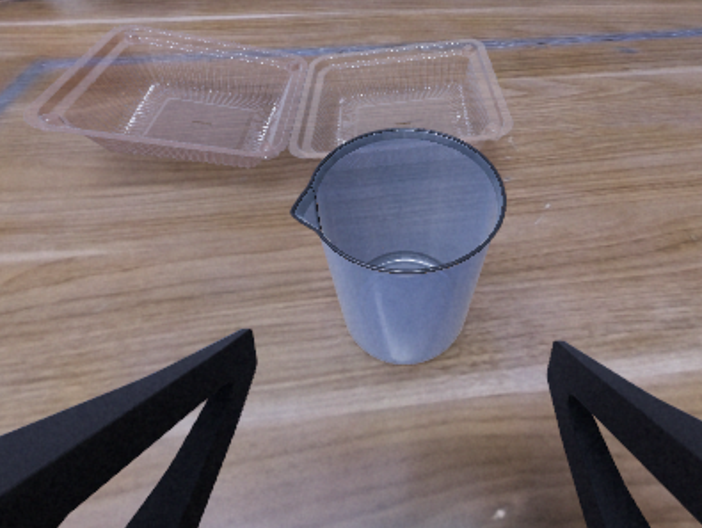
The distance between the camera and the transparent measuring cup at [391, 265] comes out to 22.5 centimeters.
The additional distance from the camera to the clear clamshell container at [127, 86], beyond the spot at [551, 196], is 6.4 centimeters.
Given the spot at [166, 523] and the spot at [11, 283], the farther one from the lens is the spot at [11, 283].
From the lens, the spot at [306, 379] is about 20.0 centimeters away.
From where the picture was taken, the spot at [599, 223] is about 22.4 centimeters away.
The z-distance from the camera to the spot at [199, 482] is 10.1 centimeters.
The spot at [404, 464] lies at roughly 17.4 centimeters from the camera.
